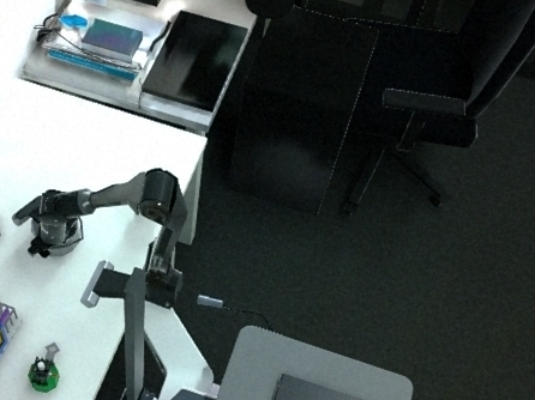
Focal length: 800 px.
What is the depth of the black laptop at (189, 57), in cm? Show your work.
Physical span ~ 22.6 cm
Endpoints: (162, 45), (228, 74)
Apparent span = sqrt((228 - 162)**2 + (74 - 45)**2) = 72 px
Distance = focal length * physical span / apparent span = 800 * 22.6 / 72 = 251.1 cm
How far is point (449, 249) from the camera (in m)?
2.994
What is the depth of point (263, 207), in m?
3.065
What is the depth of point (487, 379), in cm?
274.3
